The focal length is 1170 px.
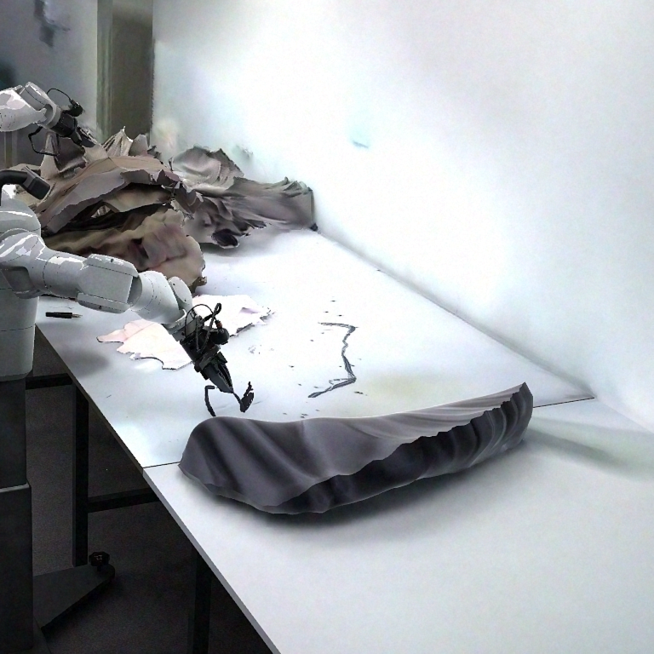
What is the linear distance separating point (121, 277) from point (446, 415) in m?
0.76

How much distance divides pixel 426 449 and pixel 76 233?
5.119 feet

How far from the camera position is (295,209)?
4375 millimetres

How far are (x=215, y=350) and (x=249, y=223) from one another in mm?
1393

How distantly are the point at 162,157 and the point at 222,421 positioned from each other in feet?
6.93

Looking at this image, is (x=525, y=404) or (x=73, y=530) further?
(x=73, y=530)

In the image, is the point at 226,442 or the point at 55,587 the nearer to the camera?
the point at 226,442

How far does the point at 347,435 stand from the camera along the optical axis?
8.133 ft

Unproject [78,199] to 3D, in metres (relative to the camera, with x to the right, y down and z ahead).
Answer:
(-0.710, -0.364, 3.346)

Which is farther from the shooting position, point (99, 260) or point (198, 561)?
point (198, 561)

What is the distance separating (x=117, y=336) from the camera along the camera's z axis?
10.461 ft

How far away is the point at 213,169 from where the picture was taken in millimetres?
4313

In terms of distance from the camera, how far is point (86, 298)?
2.39 meters

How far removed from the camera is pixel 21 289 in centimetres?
259.2

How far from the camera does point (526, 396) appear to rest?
8.657ft

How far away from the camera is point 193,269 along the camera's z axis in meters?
3.56

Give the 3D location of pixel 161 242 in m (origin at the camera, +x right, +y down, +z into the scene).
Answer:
(-0.495, -0.253, 3.495)
